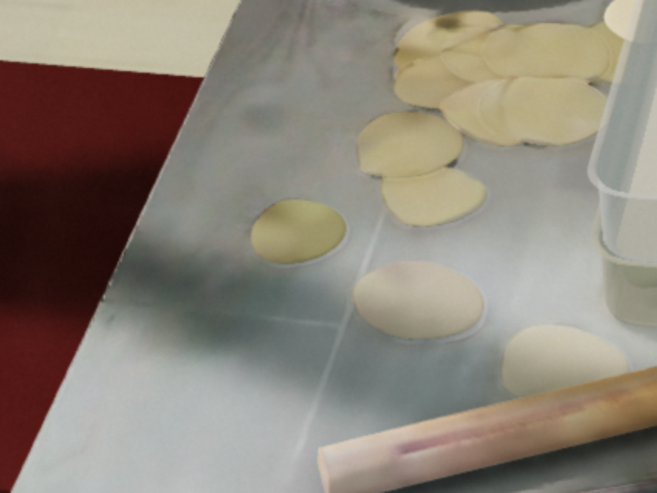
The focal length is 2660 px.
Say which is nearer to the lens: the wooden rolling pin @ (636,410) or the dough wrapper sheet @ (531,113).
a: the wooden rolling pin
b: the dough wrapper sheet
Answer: a: the wooden rolling pin
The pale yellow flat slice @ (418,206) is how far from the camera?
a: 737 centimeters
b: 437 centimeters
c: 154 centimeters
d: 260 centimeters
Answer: c: 154 centimeters
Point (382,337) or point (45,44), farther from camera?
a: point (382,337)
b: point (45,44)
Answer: b: point (45,44)
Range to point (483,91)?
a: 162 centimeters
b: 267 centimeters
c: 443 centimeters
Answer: a: 162 centimeters
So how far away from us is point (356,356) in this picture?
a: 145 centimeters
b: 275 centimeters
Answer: a: 145 centimeters
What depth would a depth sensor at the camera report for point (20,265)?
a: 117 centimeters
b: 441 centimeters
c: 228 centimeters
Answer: c: 228 centimeters
